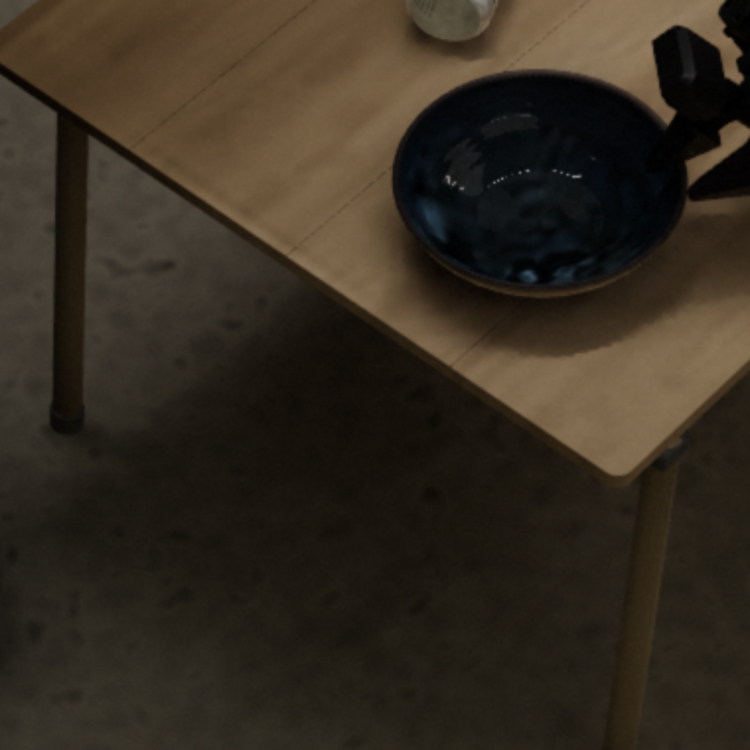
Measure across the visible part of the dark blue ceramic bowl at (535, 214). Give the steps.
Physical size ≈ 20.5 cm
Edges: (393, 183), (688, 183)
Size in the image = 688 − 393 = 295 px
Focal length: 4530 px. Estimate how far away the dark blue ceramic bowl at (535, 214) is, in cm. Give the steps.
Distance from the camera = focal length × physical size ÷ size in the image = 4530 × 20.5 ÷ 295 = 314.8 cm
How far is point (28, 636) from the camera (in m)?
3.473
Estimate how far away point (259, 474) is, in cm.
358.6
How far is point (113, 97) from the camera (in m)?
3.251
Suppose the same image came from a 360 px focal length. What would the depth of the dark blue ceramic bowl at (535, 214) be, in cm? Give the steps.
Distance from the camera = focal length × physical size ÷ size in the image = 360 × 20.5 ÷ 295 = 25.0 cm
